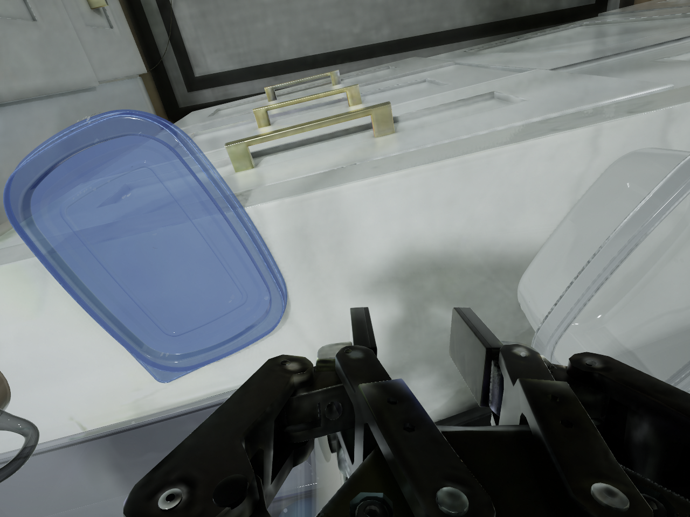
Query: How far forward of the tool tip is the blue lid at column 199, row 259, along the tool axis? Use mm.
Result: Something like 92 millimeters.
Query: Calculate the tool-frame translation, excluding approach, that aligns the gripper with the spot at column 612, row 84. Use mm.
Result: Shift it 196 millimeters right and 123 millimeters up.
Query: distance from camera to the translucent mug? Use mm.
Result: The translucent mug sits about 248 millimeters away.
Query: sideways + vertical offset from gripper axis to the blue lid
Use mm.
Result: Needs 109 millimeters left and 9 millimeters up to point at the blue lid.
